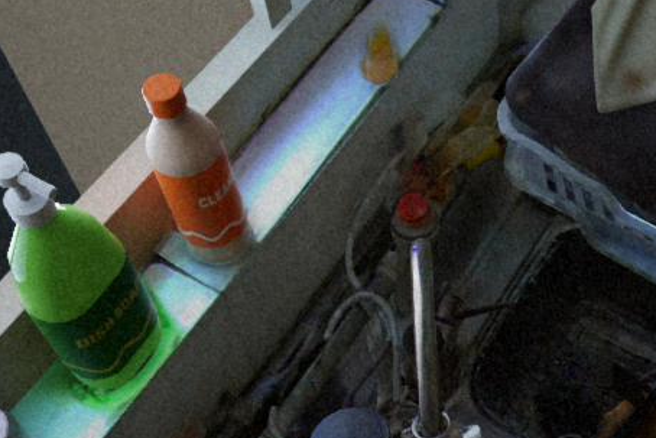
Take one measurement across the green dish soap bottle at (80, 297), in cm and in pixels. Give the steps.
True size ≈ 8.6 cm
Edges: (34, 323), (135, 269)
Size in pixels = sqrt((135 - 34)^2 + (323 - 269)^2) = 115 px
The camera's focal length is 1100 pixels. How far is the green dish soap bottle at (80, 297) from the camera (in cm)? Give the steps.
Depth = focal length * true size / size in pixels = 1100 * 8.6 / 115 = 82.3 cm
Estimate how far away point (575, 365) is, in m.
1.444
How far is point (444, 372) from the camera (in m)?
1.151
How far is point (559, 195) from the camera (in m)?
1.276
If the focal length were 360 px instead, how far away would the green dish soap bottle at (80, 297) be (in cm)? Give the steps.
Depth = focal length * true size / size in pixels = 360 * 8.6 / 115 = 26.9 cm
